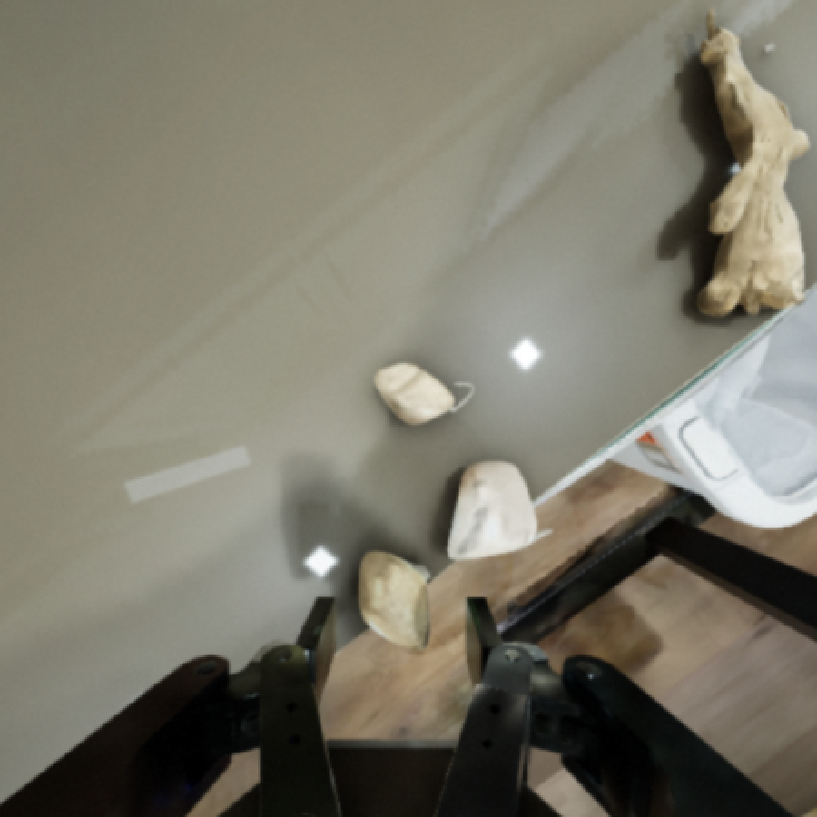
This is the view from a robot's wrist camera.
1. wrist cam: pixel (x=240, y=282) above or below the jaws' center line, how far
Round it.
Up 13 centimetres.
2. is pixel (x=209, y=538) more right than the gripper fingers
(yes/no)
No.
3. Work out how far left or right pixel (x=240, y=282) is from the claw. Round it.
Left 6 centimetres.
4. depth of pixel (x=209, y=538)
Round it.
17 centimetres.
